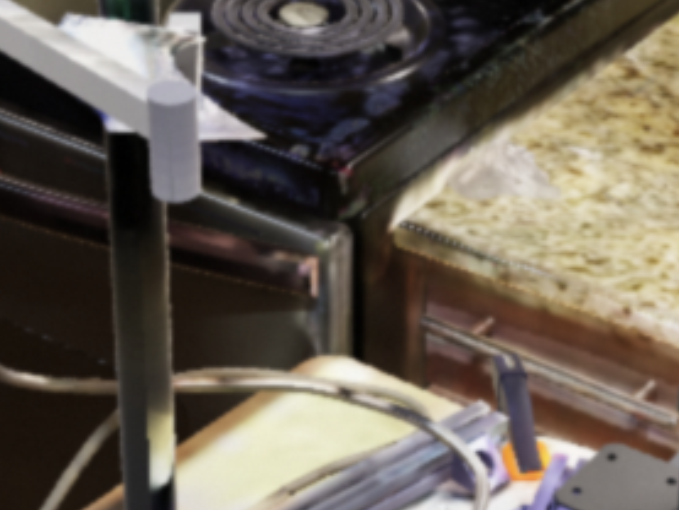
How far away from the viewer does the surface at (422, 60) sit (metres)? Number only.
1.66
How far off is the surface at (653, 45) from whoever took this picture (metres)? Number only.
1.81
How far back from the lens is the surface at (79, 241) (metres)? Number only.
1.70
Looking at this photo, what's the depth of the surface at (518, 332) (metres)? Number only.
1.60
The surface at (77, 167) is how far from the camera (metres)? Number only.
1.67
